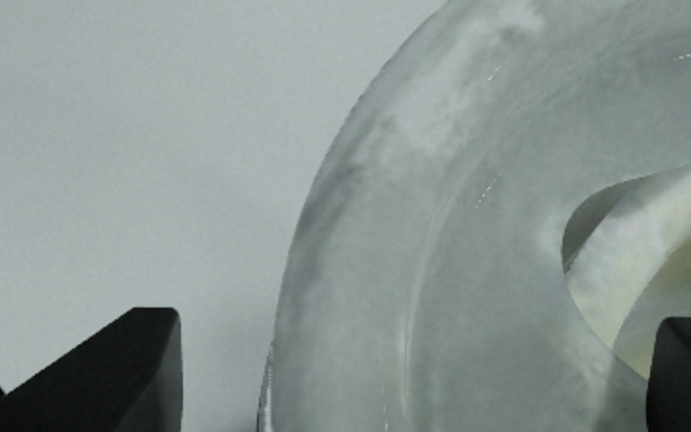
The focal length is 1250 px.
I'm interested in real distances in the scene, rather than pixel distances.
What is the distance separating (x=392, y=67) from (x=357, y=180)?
0.043 ft

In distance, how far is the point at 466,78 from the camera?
4.40 inches

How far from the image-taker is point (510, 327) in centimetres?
11.7

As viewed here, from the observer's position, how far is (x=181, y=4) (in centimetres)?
36.8

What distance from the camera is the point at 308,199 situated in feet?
0.363

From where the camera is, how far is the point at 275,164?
0.348 m

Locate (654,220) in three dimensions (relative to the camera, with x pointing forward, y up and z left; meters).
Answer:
(0.136, -0.001, -0.033)

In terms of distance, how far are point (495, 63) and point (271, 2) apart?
264 millimetres

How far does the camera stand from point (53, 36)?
363 mm

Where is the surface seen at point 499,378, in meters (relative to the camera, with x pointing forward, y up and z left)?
(0.115, -0.015, -0.014)

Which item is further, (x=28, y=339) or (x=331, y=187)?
(x=28, y=339)

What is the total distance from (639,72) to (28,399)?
0.238 feet

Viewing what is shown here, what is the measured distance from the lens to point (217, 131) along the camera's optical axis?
13.83 inches

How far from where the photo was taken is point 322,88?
35.8 cm

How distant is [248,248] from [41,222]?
2.26 inches

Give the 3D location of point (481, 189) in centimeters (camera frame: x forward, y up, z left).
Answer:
(12.2, 0.3, -1.3)

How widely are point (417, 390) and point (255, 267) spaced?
22.3 cm

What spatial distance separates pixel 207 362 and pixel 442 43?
221 millimetres

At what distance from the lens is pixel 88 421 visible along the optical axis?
81 mm
